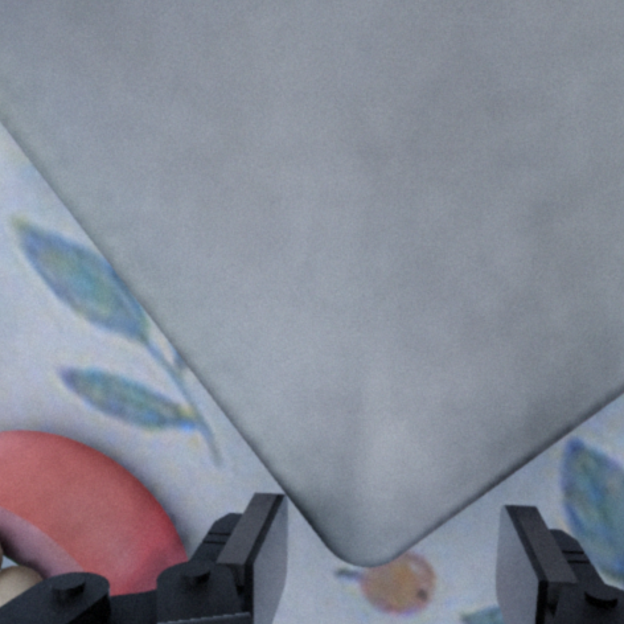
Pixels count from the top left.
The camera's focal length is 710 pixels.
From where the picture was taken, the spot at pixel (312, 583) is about 21.6 cm away.
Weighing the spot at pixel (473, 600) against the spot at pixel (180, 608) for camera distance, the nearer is the spot at pixel (180, 608).
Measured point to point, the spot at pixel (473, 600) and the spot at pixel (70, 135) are 16.8 cm apart.
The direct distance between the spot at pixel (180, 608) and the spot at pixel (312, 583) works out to 12.3 cm.
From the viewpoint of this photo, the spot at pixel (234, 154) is 14.8 cm away.
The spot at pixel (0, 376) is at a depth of 22.2 cm.
